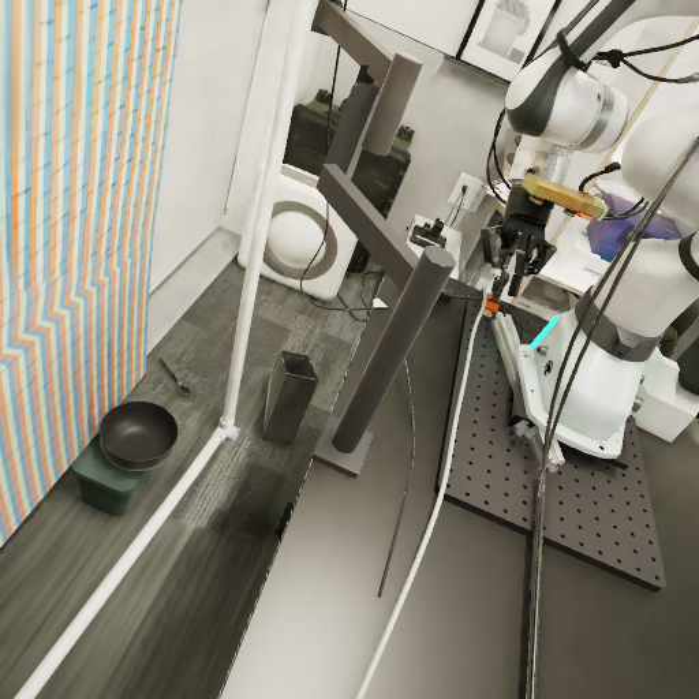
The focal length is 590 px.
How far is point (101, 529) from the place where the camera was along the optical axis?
1.47 metres

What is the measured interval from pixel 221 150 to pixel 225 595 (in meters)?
1.52

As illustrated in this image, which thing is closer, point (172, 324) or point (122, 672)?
point (122, 672)

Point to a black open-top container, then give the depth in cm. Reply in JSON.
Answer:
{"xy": [299, 387], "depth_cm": 165.8}

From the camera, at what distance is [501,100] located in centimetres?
228.5

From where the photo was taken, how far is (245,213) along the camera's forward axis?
248.0 cm

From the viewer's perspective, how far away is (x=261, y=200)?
127.2 centimetres

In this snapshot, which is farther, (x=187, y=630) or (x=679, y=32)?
(x=187, y=630)

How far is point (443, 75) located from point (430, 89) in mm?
68

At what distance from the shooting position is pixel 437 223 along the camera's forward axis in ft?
7.39

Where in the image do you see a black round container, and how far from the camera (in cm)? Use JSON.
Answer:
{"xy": [144, 440], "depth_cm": 149.9}

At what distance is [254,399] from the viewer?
192.4 cm

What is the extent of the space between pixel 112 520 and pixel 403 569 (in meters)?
1.10

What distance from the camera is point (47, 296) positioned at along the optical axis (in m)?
1.01

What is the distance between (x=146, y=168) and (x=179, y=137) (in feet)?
2.24

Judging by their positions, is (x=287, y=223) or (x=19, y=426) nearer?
(x=19, y=426)

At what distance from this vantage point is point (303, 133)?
2.30m

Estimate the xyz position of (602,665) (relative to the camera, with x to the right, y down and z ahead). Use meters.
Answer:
(0.267, 0.334, 0.625)

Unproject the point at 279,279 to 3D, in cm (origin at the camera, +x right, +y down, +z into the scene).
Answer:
(-28.0, -28.0, 236.1)
